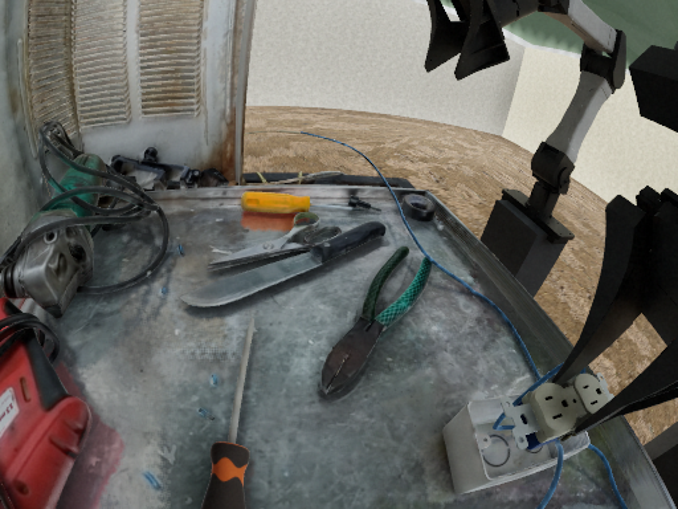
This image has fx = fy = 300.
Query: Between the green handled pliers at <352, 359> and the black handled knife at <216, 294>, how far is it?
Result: About 142 millimetres.
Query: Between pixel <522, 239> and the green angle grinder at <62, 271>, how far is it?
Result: About 722 millimetres.
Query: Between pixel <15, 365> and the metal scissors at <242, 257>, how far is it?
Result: About 254 millimetres.
